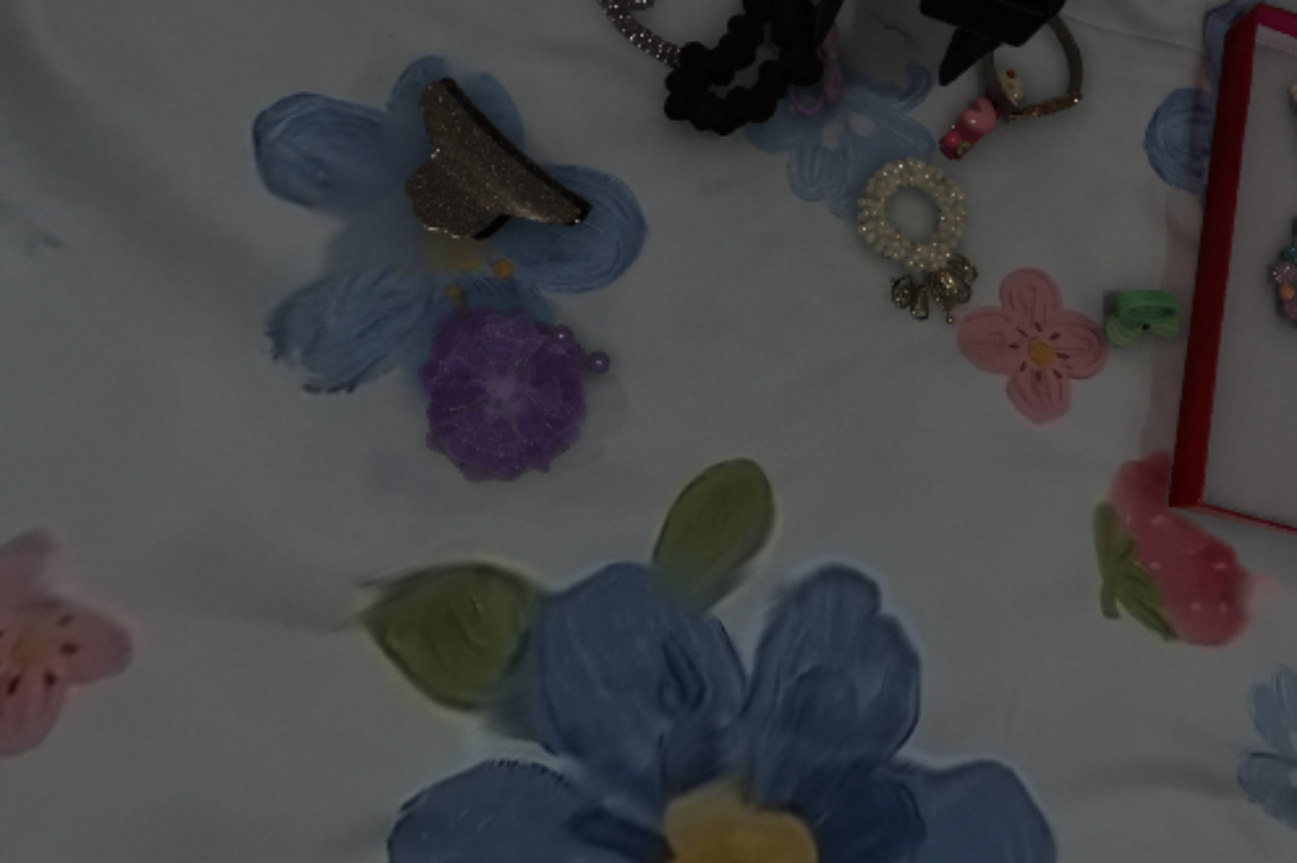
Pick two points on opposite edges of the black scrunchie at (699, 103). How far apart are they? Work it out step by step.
Actual span ≈ 8.8 cm
Edge pixels: (684, 119), (813, 9)
Span in the image = √((813 - 684)² + (119 - 9)²) = 170 px
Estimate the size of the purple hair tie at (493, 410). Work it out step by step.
Actual span ≈ 7.9 cm
Edge pixels: (465, 478), (533, 318)
Span in the image = √((533 - 465)² + (478 - 318)²) = 174 px
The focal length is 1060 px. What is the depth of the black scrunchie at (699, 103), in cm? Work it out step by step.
Distance from the camera = focal length × actual span / span in the image = 1060 × 8.8 / 170 = 54.9 cm
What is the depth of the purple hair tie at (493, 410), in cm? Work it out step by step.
Distance from the camera = focal length × actual span / span in the image = 1060 × 7.9 / 174 = 48.1 cm
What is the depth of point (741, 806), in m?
0.477
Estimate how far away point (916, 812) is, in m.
0.489
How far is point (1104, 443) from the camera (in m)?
0.568
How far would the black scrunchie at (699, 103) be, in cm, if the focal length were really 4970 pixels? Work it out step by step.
Distance from the camera = focal length × actual span / span in the image = 4970 × 8.8 / 170 = 257.3 cm
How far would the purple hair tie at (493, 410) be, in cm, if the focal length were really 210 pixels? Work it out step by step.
Distance from the camera = focal length × actual span / span in the image = 210 × 7.9 / 174 = 9.5 cm
